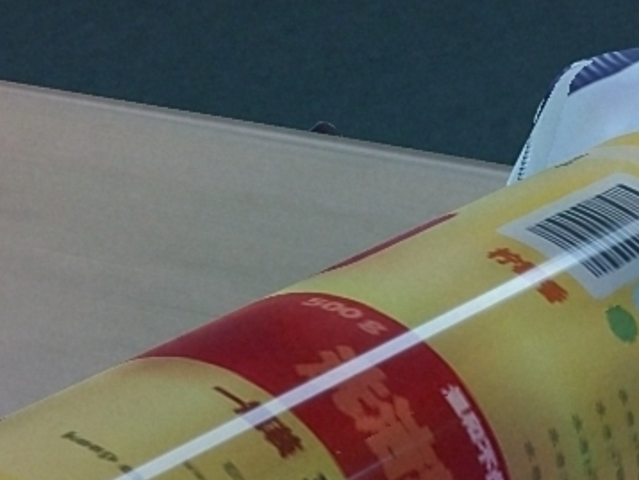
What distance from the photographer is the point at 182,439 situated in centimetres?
42.9

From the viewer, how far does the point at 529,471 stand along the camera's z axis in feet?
1.53

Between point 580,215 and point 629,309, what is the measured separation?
20mm

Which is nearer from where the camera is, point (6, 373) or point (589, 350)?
point (589, 350)

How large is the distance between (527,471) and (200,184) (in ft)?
0.87

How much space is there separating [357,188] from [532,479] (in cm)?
25.7

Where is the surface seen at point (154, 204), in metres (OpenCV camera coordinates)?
(-0.034, -0.007, 0.711)

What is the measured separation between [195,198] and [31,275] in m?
0.06

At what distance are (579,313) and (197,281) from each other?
0.613ft

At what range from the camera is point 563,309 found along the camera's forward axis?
486 millimetres

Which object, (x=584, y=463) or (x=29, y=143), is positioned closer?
(x=584, y=463)

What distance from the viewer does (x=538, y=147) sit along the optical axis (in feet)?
2.02

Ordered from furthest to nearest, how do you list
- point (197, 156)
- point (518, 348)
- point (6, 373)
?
1. point (197, 156)
2. point (6, 373)
3. point (518, 348)

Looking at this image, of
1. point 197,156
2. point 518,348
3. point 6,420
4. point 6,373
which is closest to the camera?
point 6,420

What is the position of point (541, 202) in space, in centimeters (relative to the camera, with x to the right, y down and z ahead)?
(3.3, -0.6, 51.2)

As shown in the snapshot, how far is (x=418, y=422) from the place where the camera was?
454 millimetres

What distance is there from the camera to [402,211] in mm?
705

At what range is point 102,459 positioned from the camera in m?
0.42

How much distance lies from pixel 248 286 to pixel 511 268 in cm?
17.7

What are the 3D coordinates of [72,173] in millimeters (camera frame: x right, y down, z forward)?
(-53, -14, 732)

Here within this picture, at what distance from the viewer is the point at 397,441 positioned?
1.475 ft

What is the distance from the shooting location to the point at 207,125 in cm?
76.5

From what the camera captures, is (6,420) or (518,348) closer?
(6,420)
